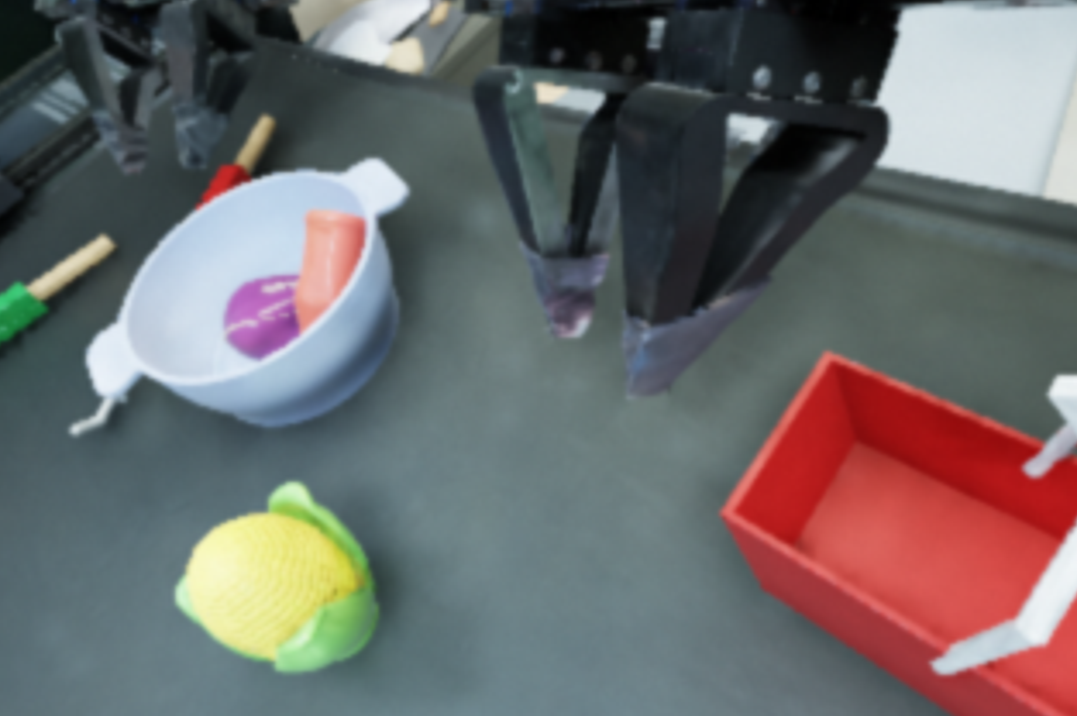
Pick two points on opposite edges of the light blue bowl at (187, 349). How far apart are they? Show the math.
Actual size ~ 12.4 cm
Opposite edges: (138, 277), (395, 298)
Apparent size = sqrt((395 - 138)**2 + (298 - 277)**2) = 258 px
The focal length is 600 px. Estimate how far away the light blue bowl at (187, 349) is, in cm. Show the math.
Depth = focal length * actual size / apparent size = 600 * 12.4 / 258 = 28.8 cm
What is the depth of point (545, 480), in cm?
22.8
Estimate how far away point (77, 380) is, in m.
0.331
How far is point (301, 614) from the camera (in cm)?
16.8
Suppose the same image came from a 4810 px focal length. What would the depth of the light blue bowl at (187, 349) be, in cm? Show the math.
Depth = focal length * actual size / apparent size = 4810 * 12.4 / 258 = 231.2 cm
